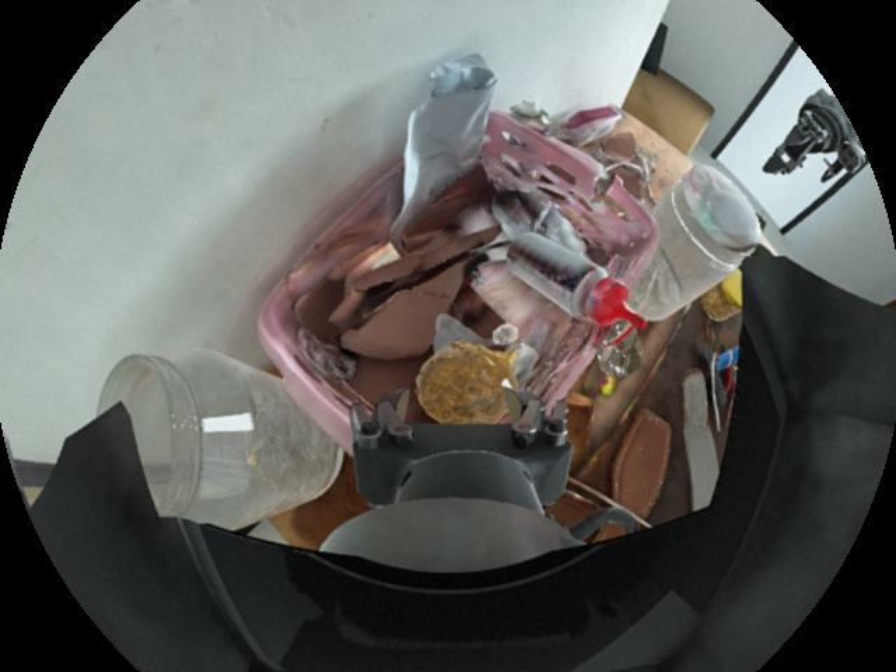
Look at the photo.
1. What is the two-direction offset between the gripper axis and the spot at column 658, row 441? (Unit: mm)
right by 246 and down by 93
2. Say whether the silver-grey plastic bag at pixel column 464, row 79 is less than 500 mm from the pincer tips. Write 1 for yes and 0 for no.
1
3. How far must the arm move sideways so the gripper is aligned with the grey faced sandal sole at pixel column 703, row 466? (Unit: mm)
right by 330
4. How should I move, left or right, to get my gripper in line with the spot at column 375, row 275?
left
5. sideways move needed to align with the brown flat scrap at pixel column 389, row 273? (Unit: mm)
left by 65
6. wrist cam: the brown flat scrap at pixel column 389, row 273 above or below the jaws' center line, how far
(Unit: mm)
up by 94
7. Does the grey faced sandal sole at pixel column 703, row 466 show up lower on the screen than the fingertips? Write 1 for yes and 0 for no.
1
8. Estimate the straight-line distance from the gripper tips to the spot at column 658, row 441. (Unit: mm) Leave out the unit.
269
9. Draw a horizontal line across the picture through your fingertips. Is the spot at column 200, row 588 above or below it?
below
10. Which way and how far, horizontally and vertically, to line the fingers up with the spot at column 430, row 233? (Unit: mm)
left by 27 and up by 144
